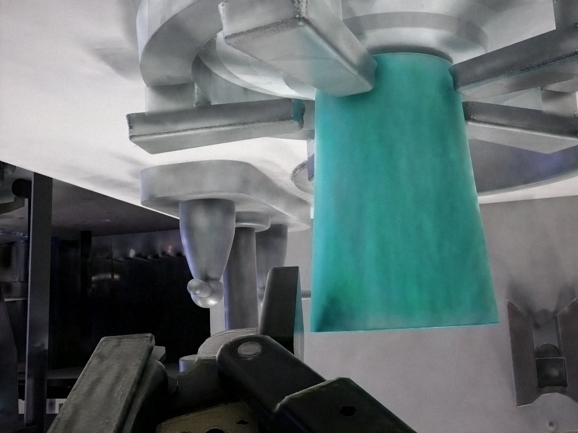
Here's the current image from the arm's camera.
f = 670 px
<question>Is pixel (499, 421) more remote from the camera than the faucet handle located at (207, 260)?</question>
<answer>Yes</answer>
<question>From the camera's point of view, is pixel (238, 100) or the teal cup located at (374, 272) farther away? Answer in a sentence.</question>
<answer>Of the teal cup located at (374, 272) and pixel (238, 100), the one farther from the camera is pixel (238, 100).</answer>
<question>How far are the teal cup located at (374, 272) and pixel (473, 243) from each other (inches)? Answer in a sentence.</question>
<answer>As the crow flies, the teal cup located at (374, 272) to pixel (473, 243) is 1.0in.</answer>
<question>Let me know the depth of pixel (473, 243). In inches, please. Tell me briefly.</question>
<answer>In this image, the depth of pixel (473, 243) is roughly 6.3in.</answer>
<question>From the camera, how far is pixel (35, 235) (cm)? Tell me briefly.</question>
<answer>In this image, the depth of pixel (35, 235) is roughly 145.9cm.</answer>
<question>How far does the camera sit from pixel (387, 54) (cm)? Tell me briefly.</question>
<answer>The camera sees pixel (387, 54) at a depth of 16.4cm.</answer>
